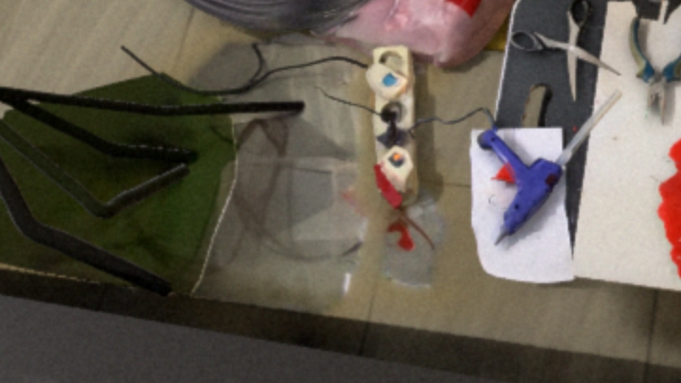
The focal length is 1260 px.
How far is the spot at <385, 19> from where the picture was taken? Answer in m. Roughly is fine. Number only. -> 1.9
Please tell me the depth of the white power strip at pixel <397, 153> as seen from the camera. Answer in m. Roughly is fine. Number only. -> 1.8
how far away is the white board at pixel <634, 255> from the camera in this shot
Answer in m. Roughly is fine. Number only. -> 1.5
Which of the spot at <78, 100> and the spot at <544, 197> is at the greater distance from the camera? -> spot at <78, 100>
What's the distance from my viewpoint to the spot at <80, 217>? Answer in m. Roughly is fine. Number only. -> 2.0
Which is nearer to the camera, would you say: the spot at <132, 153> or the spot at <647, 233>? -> spot at <647, 233>
